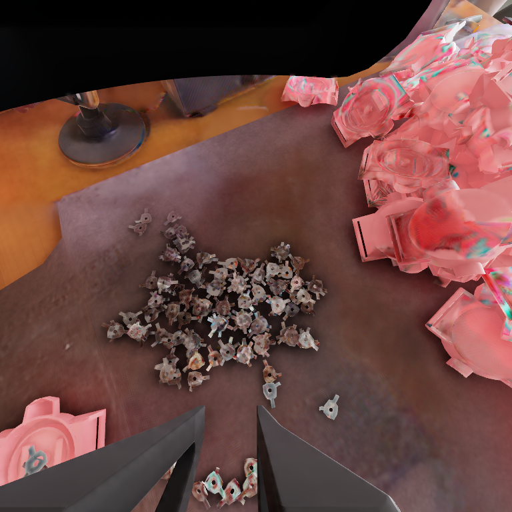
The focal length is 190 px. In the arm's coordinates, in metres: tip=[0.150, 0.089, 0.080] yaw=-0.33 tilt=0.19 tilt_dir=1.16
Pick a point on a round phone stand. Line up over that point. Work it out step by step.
Round phone stand: at (109, 121)
Where the gripper would land: (236, 393)
Gap right in the image ≈ -0.126 m
Gap up in the image ≈ 0.224 m
Image right, in the arm's axes = (cos(yaw), sin(yaw)) = (cos(-0.33), sin(-0.33)) = (0.946, -0.324)
Image up, in the arm's axes = (-sin(yaw), cos(yaw)) = (0.324, 0.946)
Move = gap right × image right + gap up × image up = -0.126 × (0.946, -0.324) + 0.224 × (0.324, 0.946) = (-0.047, 0.253) m
New position = tip + move = (0.150, 0.089) + (-0.047, 0.253) = (0.103, 0.342) m
Distance to move = √((-0.047)² + 0.253²) = 0.257 m
Lined up to begin with (within 0.02 m)? 0.257 ≥ 0.02, so no
